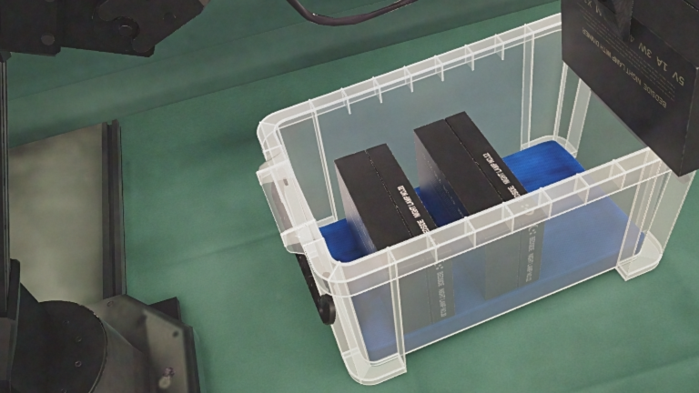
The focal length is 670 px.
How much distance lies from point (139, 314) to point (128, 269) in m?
0.087

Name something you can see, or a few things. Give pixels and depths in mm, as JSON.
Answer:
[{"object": "dark grey box", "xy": [369, 232], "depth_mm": 540}]

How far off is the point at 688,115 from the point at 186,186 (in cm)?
53.8

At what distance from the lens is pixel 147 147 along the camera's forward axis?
816mm

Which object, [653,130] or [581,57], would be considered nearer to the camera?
[653,130]

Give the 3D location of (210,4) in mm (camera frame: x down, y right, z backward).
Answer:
(-222, -160, -776)

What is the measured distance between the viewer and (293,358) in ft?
1.976

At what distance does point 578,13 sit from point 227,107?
495 mm

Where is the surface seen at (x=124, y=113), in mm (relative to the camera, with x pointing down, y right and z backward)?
(-102, -275, -822)

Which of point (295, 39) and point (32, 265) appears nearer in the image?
point (32, 265)

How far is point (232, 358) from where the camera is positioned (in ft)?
2.004

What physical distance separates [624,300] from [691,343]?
62 millimetres

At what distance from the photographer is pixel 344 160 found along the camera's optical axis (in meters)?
0.604

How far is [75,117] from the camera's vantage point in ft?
2.665

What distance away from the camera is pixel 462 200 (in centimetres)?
54.6

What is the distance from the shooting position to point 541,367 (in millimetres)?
566

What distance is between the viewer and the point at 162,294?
669mm

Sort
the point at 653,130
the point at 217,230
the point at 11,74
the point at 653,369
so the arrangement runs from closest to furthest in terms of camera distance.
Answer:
the point at 653,130
the point at 653,369
the point at 217,230
the point at 11,74
